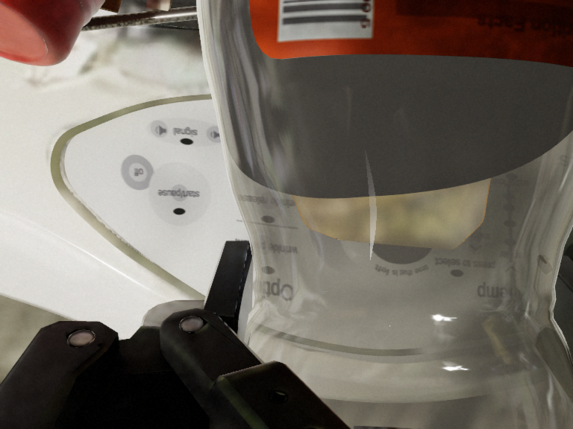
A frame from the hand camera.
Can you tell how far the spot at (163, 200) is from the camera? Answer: about 334 mm
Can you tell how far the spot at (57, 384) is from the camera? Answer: about 100 mm
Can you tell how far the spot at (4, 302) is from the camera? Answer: about 641 mm
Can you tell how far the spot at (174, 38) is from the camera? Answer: about 352 mm
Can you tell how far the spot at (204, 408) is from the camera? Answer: about 102 mm
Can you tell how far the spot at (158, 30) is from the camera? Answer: about 351 mm
